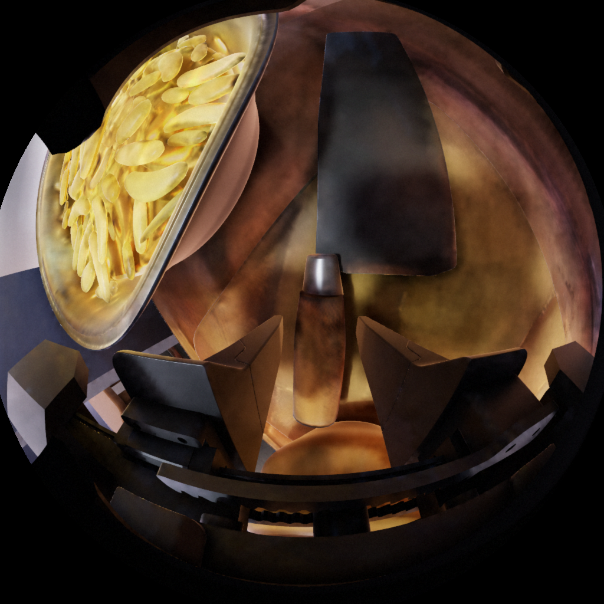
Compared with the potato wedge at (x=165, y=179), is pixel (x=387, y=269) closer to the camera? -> No.
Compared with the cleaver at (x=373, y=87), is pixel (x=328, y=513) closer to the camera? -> Yes.
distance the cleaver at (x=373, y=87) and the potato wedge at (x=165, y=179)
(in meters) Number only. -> 0.118
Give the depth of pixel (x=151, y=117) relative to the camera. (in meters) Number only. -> 0.076
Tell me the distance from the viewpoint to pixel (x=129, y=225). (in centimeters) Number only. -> 9.6
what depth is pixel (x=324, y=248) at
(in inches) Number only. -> 4.0
